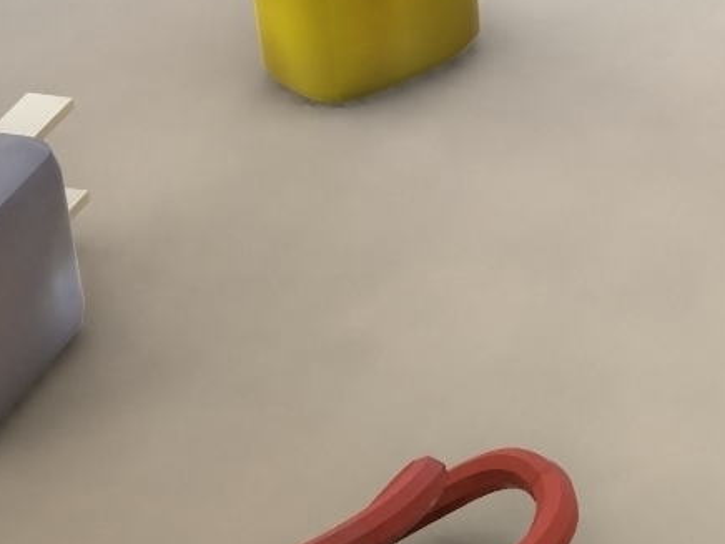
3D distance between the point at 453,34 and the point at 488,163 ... 28 mm
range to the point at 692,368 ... 338 mm
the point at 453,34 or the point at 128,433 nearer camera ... the point at 128,433
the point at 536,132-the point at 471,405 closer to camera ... the point at 471,405
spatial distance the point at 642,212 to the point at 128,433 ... 71 mm
